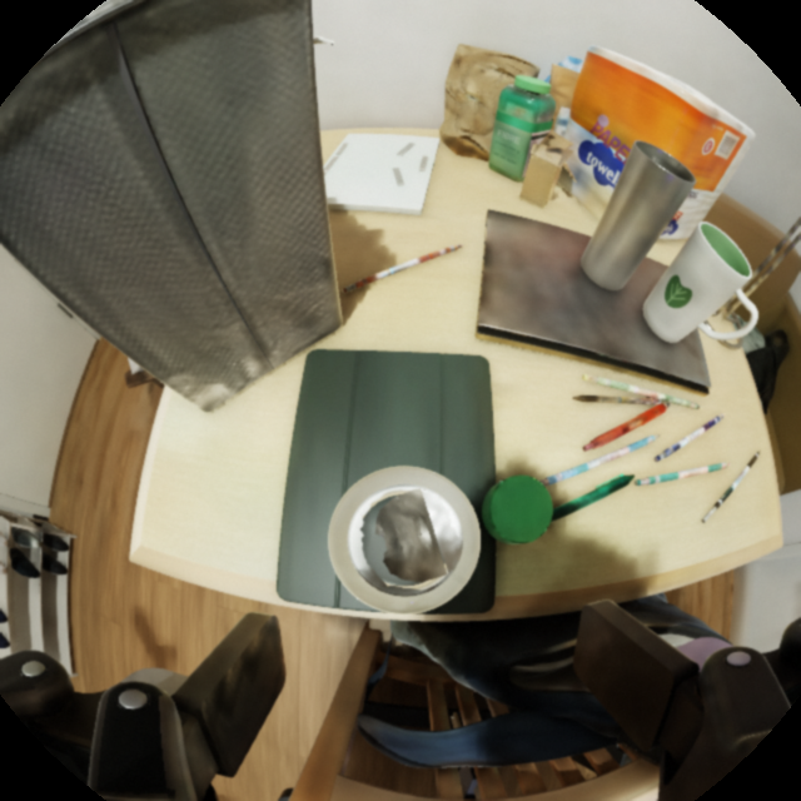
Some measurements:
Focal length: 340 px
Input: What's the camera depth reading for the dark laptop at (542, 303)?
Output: 36.9 centimeters, roughly.
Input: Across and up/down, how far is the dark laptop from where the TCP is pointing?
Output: Just 16.0 centimeters to the right and 21.5 centimeters up.
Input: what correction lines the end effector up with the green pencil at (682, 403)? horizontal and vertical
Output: About 35.3 centimeters to the right and 9.3 centimeters up.
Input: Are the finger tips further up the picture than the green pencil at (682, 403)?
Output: No.
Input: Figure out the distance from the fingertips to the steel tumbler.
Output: My estimate: 40.9 centimeters.
